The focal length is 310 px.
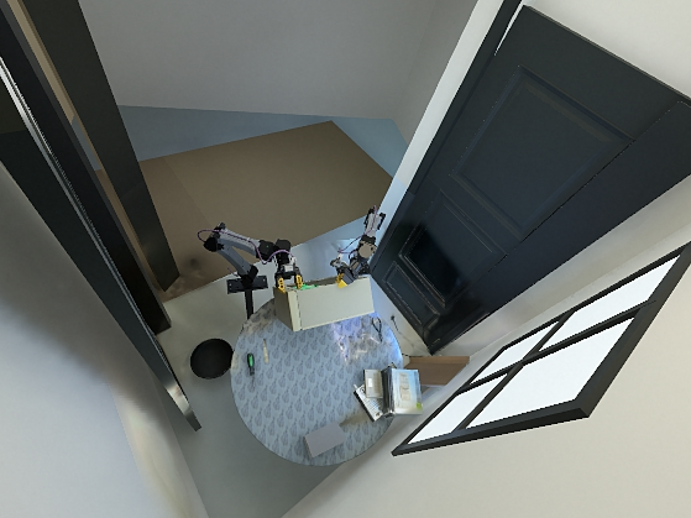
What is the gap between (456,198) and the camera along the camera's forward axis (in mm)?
1733

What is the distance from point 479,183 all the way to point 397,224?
2.310ft

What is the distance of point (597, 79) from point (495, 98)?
14.91 inches

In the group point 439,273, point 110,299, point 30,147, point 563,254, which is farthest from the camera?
point 439,273

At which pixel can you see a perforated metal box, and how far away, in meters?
(375, 406), 1.461 meters

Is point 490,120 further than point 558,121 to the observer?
Yes

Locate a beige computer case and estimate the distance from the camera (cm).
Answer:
(292,309), 130.4 cm

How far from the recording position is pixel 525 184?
140.8 centimetres

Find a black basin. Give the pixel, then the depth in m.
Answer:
(203, 360), 2.074 m

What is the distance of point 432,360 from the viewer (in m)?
2.17

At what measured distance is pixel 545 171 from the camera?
1.32 meters

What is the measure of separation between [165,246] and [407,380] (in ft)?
5.52

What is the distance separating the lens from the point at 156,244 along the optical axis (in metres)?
1.93

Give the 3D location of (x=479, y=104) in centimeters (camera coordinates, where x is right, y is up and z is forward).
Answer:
(62.9, 72.3, 143.6)

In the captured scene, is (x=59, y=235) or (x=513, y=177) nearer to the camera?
(x=59, y=235)

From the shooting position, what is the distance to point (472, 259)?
1806 mm

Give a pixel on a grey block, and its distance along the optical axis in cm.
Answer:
(330,438), 132.0 cm

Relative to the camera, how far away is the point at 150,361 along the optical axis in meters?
0.89

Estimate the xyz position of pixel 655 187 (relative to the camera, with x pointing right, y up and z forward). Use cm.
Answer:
(103.9, 23.8, 102.0)

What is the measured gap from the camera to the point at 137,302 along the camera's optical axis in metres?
1.73

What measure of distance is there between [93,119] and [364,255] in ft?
3.91
